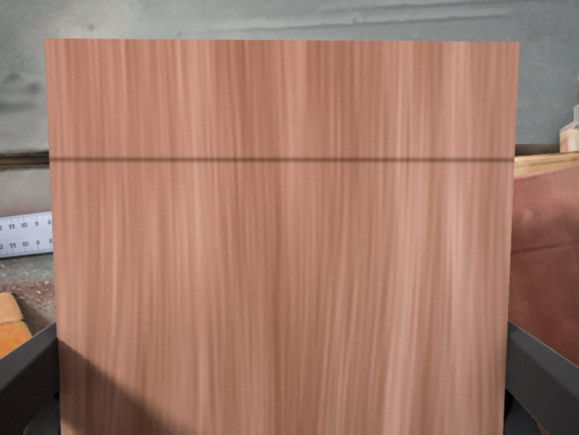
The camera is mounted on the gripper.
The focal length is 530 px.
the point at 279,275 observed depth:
9.3 cm
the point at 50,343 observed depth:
9.0 cm
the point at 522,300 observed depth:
17.2 cm
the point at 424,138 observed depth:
9.1 cm
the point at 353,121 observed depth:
9.1 cm
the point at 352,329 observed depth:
9.4 cm
